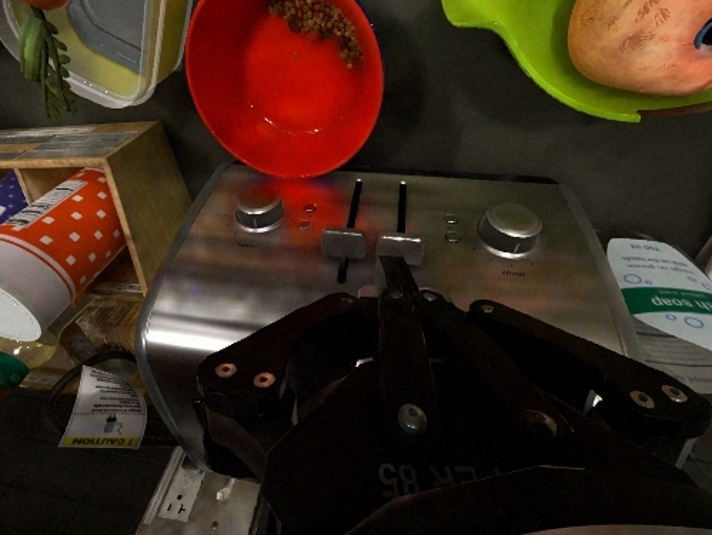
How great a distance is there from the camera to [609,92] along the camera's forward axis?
0.22 m

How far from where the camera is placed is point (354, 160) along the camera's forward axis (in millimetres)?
325

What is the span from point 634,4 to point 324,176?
0.648 ft

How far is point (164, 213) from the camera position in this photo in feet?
1.08

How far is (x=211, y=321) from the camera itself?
0.682 feet

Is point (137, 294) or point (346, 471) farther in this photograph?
point (137, 294)

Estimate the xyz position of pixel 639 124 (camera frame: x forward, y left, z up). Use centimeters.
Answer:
(28.5, -20.9, 10.8)

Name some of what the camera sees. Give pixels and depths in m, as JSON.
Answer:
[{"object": "red bowl", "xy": [301, 119], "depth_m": 0.291}]

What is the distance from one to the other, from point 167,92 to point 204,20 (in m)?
0.10

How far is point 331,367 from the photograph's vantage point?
12.0cm

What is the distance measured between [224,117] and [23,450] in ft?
1.58

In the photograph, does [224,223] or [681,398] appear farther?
[224,223]

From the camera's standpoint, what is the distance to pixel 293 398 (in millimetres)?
92

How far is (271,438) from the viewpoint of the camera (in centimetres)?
8.1

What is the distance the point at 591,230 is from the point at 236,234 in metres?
0.24

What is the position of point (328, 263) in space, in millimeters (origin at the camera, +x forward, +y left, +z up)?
(227, 19, 4)

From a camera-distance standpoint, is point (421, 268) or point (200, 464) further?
point (200, 464)

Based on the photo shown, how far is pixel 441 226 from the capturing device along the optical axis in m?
0.25
